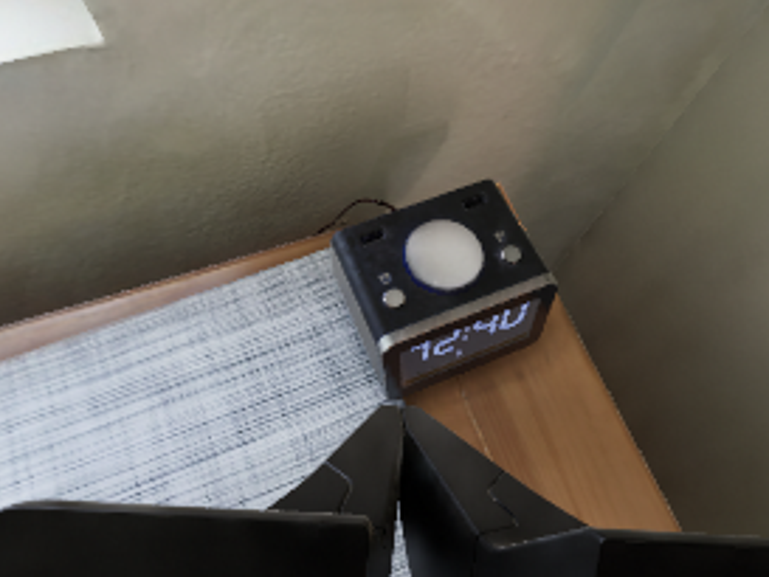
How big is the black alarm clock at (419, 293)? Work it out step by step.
Physical span ~ 10.1 cm
Edges: (355, 320), (534, 247)
Span in pixels = sqrt((534 - 355)**2 + (320 - 247)**2) = 193 px
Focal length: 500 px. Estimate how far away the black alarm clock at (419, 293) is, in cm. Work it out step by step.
Depth = focal length * physical span / span in pixels = 500 * 10.1 / 193 = 26.2 cm
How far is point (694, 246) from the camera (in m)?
0.527
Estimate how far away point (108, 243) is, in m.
0.399
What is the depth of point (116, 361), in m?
0.298
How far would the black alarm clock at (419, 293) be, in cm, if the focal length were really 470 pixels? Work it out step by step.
Depth = focal length * physical span / span in pixels = 470 * 10.1 / 193 = 24.6 cm
